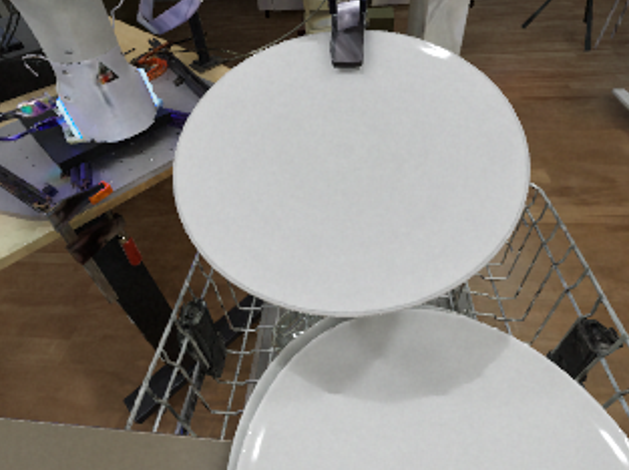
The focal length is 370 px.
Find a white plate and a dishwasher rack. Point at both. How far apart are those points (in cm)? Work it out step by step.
White plate: at (270, 185), depth ≈ 21.9 cm
Dishwasher rack: at (589, 346), depth ≈ 42.7 cm
Offset across the image ≈ 38.7 cm
Depth offset = 42.7 - 21.9 = 20.8 cm
Distance = √(offset across the image² + depth offset²) = √(38.7² + 20.8²) = 43.9 cm
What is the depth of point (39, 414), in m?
1.119
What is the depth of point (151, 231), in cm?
165.1
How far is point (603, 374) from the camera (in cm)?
108.0
